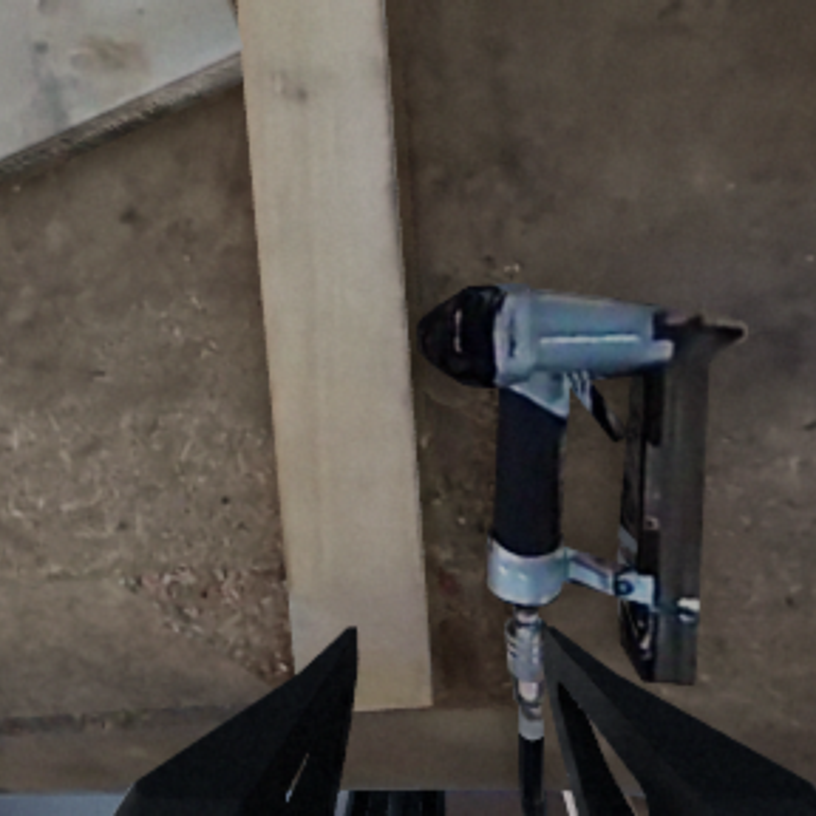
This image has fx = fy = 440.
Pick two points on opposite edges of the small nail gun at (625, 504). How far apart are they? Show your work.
Actual span ~ 21.9 cm
Edge pixels: (569, 292), (674, 685)
Apparent span = sqrt((674 - 569)**2 + (685 - 292)**2) = 407 px
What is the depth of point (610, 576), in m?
0.24
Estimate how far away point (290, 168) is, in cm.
23.5
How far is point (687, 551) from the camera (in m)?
0.23
